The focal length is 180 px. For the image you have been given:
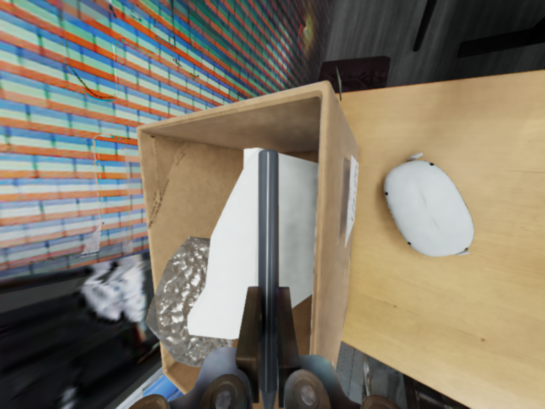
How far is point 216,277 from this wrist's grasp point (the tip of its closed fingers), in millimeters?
113

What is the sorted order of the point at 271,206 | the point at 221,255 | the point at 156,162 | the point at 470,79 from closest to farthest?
the point at 271,206, the point at 221,255, the point at 156,162, the point at 470,79

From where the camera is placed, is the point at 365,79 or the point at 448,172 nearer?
the point at 448,172

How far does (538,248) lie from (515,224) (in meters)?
0.045

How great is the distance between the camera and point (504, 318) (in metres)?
0.304

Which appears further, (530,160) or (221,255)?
(530,160)

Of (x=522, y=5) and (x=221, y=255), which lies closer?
(x=221, y=255)

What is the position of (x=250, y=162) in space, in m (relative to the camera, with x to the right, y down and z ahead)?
(-0.024, -0.046, 0.191)

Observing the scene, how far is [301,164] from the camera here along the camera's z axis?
0.269m

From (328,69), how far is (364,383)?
2.269 metres

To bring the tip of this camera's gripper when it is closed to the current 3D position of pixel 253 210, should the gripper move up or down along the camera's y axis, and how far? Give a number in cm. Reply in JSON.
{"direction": "up", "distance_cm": 4.4}

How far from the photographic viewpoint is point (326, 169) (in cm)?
12.5

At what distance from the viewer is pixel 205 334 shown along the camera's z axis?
18.9 cm

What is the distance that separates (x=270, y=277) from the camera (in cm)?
8.7

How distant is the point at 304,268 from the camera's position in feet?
1.057

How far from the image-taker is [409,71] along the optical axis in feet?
3.207

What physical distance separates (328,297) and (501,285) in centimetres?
36.5

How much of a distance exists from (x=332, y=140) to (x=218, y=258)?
15.7 cm

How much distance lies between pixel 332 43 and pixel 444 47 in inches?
23.81

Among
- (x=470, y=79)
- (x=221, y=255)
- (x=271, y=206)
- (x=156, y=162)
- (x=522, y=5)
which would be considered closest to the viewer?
(x=271, y=206)

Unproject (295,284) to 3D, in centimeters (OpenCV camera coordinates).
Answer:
(4.0, 13.7, 30.1)

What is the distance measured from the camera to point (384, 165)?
0.364m

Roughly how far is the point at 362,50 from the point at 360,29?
4.88 inches

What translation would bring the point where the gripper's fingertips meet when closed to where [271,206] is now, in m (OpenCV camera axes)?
(0.001, -0.050, -0.005)

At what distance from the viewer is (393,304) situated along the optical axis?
1.266 ft

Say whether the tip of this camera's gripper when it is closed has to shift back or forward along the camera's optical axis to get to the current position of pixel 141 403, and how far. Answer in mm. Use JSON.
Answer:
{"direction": "back", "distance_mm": 48}

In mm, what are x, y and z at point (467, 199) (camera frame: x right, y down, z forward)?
(344, -8, 309)
